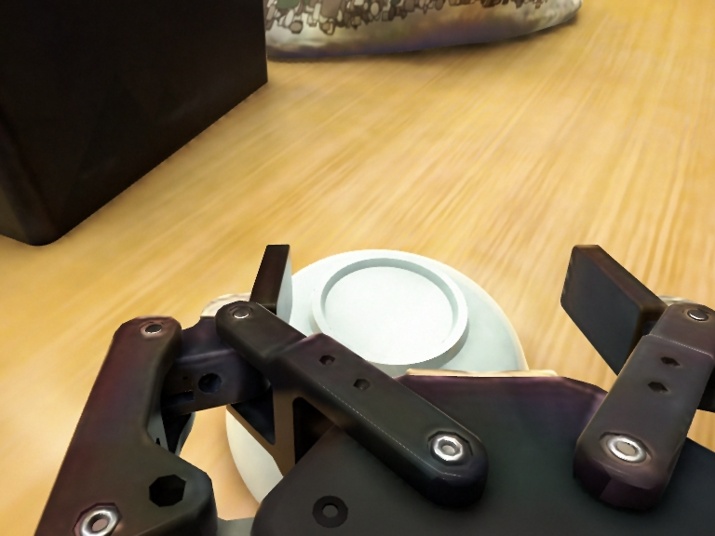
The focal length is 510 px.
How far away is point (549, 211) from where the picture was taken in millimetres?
339

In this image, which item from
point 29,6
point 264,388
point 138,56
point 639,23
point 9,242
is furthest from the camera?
point 639,23

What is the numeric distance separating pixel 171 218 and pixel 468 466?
0.285 metres

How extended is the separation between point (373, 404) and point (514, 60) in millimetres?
532

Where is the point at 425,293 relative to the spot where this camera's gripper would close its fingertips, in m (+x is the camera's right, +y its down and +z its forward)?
(0.004, 0.015, 0.018)

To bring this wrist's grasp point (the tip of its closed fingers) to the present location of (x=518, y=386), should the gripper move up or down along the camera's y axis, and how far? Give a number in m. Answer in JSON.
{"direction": "down", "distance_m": 0.028}

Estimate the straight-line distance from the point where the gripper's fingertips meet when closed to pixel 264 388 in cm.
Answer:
7.6

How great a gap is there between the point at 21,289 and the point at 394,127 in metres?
0.289

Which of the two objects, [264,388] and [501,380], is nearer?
[501,380]

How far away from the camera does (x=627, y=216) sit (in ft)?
1.109

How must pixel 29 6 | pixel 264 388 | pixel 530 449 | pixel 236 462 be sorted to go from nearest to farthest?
pixel 530 449 → pixel 264 388 → pixel 236 462 → pixel 29 6

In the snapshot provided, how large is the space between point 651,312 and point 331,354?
0.081 m

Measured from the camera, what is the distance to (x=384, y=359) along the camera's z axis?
6.46 inches

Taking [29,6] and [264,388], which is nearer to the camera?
[264,388]

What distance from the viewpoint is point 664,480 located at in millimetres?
74

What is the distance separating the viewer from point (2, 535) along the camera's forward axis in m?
0.176

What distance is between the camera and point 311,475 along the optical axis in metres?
0.078

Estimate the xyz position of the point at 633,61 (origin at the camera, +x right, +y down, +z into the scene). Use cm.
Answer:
(27.5, -20.7, 53.8)

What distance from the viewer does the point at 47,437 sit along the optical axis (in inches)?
8.04

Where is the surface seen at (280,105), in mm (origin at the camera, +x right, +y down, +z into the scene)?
(-67, -142, 444)

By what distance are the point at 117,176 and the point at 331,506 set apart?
0.314 meters

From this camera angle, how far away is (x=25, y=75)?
0.249m

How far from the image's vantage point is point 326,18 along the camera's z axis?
50.1 cm

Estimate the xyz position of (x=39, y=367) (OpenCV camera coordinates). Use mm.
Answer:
(-149, 47, 230)

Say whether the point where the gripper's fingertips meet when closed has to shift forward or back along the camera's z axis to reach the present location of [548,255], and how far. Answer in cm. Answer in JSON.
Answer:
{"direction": "forward", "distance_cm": 13.2}

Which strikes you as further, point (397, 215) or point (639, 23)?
point (639, 23)
